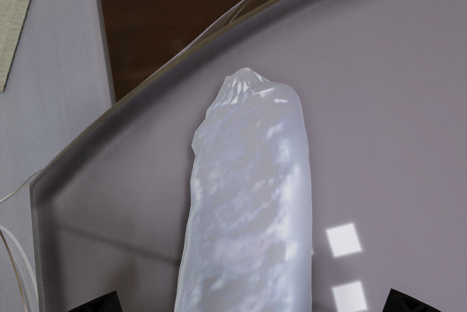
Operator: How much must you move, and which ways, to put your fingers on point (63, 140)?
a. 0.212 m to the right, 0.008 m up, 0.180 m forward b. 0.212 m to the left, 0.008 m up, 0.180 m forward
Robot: b
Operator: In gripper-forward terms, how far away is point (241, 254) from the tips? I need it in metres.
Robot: 0.011 m.
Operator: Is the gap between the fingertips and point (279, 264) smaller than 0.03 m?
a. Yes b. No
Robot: a
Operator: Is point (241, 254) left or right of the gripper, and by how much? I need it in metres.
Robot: 0.006 m to the left.
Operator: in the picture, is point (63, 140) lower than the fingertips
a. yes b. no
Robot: b
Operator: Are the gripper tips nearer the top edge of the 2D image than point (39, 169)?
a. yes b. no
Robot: b
